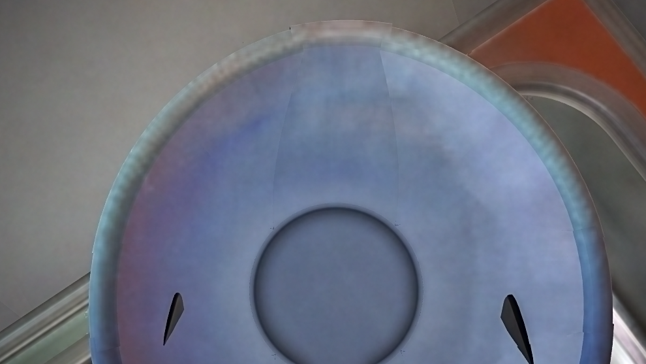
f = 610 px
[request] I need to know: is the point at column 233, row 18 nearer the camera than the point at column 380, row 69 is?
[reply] no
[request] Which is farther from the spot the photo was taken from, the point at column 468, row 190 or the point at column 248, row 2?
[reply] the point at column 248, row 2
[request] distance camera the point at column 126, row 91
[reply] 0.268m
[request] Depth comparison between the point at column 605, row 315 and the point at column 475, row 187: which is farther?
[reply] the point at column 475, row 187
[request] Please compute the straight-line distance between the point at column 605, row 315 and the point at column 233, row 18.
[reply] 0.218m
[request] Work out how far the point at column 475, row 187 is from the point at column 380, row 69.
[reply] 0.036m
